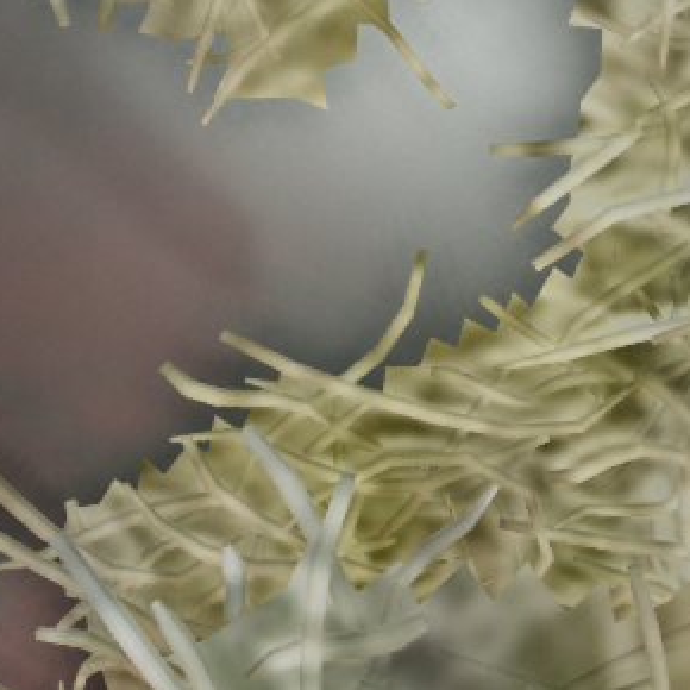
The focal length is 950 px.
Is it the spot at <331, 534> or the spot at <405, 124> that's farther from the camera?
the spot at <405, 124>
I'm trying to tell which is farther from the camera, the spot at <527, 46> or the spot at <146, 596>.
the spot at <146, 596>
Distance of the spot at <120, 108> from camera < 80 mm? Yes or no?
no
what is distance of the spot at <136, 110> to the camera
188 mm
How far away from the viewer does the spot at <569, 353> sit?
176 mm
Roughly how far is the spot at <405, 124> from the spot at <527, 46> in the actual scene?
28 mm
